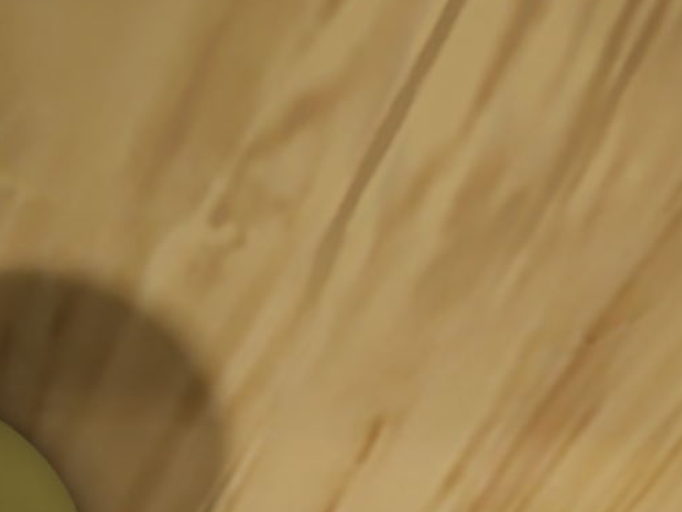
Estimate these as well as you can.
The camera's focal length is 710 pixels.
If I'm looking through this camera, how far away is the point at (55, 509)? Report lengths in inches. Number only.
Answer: 7.9
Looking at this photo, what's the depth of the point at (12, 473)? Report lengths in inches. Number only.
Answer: 7.5
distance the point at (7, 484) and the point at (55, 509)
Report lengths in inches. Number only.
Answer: 0.8
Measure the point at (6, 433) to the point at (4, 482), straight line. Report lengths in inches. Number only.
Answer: 0.8
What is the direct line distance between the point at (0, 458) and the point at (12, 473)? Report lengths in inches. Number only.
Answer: 0.2
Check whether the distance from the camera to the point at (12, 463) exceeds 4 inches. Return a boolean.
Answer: True
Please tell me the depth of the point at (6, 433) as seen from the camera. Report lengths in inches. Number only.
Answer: 7.9
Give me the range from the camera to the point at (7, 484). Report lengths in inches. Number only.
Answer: 7.4
